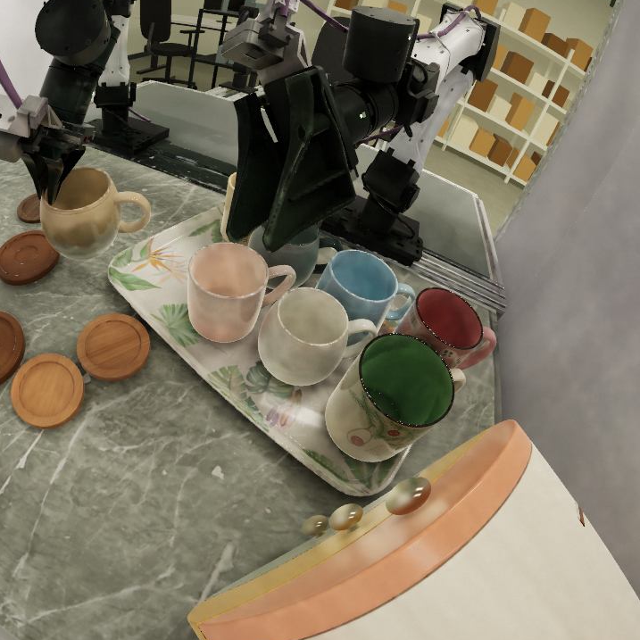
If I'm looking through this camera, how far away is the light grey cup at (x=304, y=347)?
A: 18.9 cm B: 10.4 cm C: 34.1 cm D: 61.7 cm
C: 34.1 cm
Quick one: depth of point (x=23, y=157)?
A: 10.9 cm B: 23.4 cm
B: 23.4 cm
Checking: how far is the tan cup at (x=87, y=214) from my camera right now?
A: 30.6 cm B: 49.4 cm
A: 30.6 cm
Depth reading at point (x=347, y=121)?
A: 25.8 cm B: 122.2 cm C: 265.7 cm D: 56.2 cm
A: 25.8 cm
How far back from the lens is the pink cup at (x=230, y=270)?
A: 42.5 cm B: 71.8 cm C: 121.1 cm
A: 42.5 cm
camera to point (x=307, y=464) longer than camera to the floral cup at (x=397, y=366)?
A: No B: Yes
A: No
What depth does the camera see the light brown coaster at (x=62, y=395) at?
A: 30.6 cm B: 17.8 cm
A: 30.6 cm
